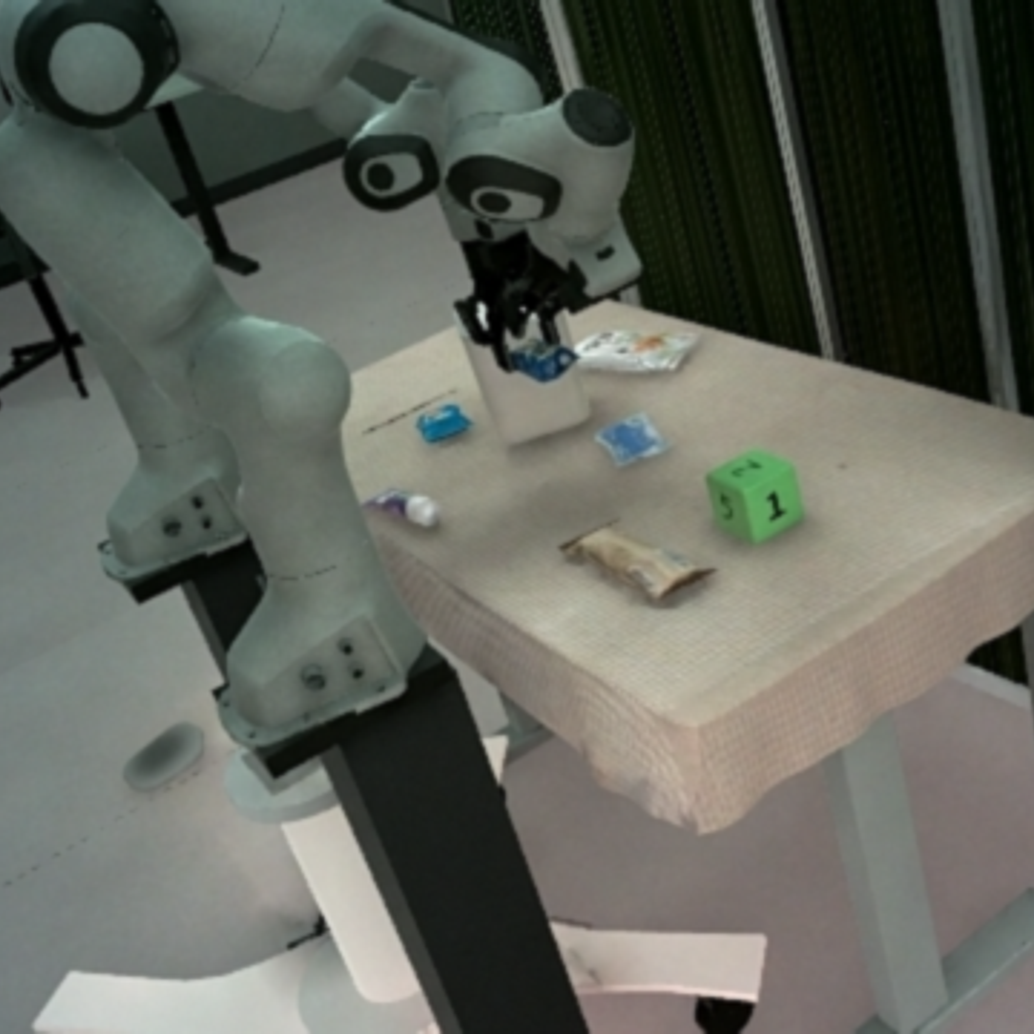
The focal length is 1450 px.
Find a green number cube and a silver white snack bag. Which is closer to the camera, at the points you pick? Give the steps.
Green number cube: pixel (762, 512), depth ≈ 156.4 cm
Silver white snack bag: pixel (639, 348), depth ≈ 207.0 cm
Comparison: 156.4 < 207.0
Closer: green number cube
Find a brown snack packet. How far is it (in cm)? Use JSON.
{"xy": [613, 550], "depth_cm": 157.8}
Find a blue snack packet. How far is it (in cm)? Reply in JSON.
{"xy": [544, 360], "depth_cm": 170.0}
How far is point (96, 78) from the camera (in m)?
1.090
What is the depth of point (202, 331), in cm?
133.4
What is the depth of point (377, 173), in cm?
160.9
